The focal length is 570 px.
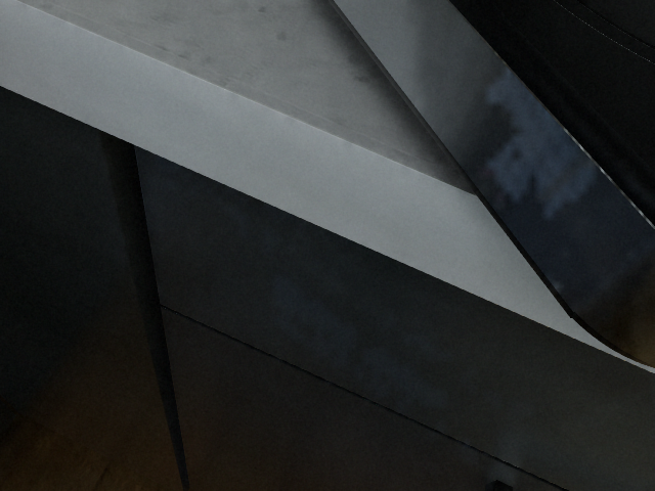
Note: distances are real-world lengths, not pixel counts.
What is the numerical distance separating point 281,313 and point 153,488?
786 millimetres

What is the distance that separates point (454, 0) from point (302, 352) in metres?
0.21

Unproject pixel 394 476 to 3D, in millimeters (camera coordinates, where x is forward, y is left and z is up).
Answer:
(388, -46, -158)

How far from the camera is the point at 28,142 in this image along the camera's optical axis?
0.22 metres

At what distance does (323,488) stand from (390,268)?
34.9 cm

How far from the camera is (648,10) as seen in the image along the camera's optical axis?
0.12m

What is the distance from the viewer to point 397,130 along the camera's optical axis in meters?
0.14

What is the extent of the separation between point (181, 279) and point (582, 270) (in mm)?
213

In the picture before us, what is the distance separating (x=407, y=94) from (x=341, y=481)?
38.9cm

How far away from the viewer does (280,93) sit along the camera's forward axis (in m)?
0.14

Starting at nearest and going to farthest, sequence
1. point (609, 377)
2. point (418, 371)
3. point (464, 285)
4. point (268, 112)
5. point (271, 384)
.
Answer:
point (268, 112), point (464, 285), point (609, 377), point (418, 371), point (271, 384)

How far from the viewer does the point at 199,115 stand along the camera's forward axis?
0.483 ft

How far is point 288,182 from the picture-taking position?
0.15 meters

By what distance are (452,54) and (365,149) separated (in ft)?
0.10

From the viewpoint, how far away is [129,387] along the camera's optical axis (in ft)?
1.47

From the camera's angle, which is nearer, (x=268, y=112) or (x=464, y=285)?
(x=268, y=112)

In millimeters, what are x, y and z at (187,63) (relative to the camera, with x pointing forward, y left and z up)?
(139, 34, 45)

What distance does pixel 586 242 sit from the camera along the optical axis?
0.319 feet

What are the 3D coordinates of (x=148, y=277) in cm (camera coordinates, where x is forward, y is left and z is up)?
(29.5, 9.3, -1.7)

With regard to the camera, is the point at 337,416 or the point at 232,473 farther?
the point at 232,473

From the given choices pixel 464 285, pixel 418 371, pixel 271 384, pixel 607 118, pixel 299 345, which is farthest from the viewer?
pixel 271 384

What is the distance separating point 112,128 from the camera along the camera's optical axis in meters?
0.17

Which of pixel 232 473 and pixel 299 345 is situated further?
pixel 232 473
